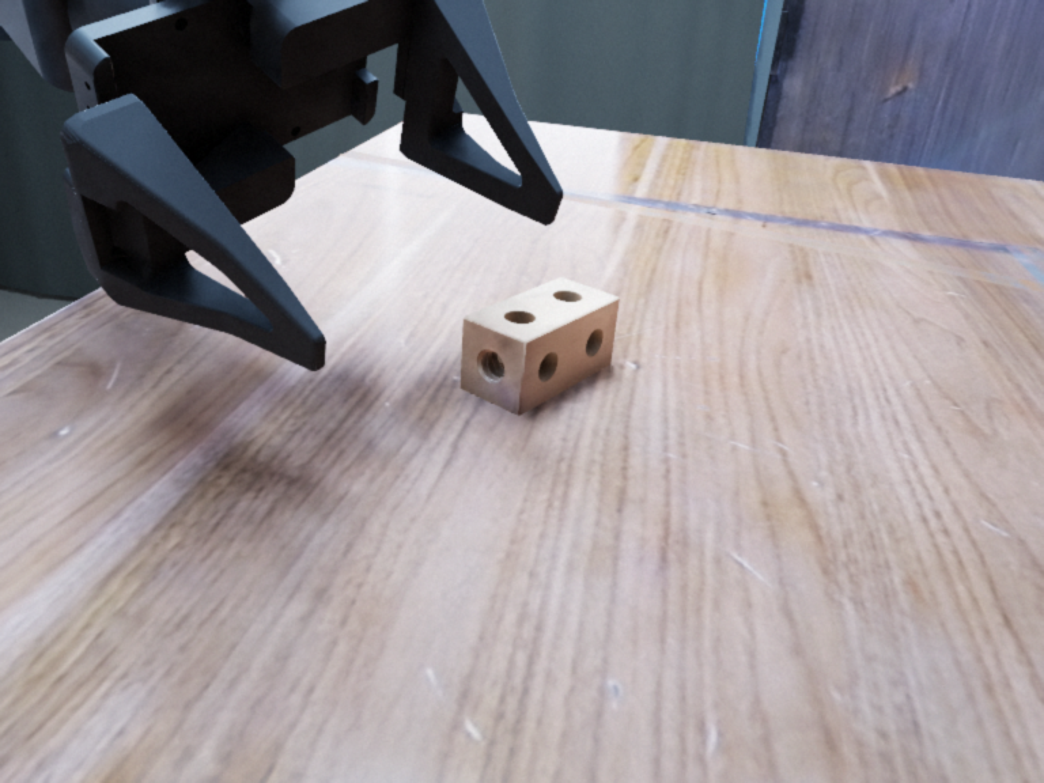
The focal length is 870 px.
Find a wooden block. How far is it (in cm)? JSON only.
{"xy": [507, 350], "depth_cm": 30.6}
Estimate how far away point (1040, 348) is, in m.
0.404
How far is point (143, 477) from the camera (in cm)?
26.5
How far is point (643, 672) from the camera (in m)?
0.210
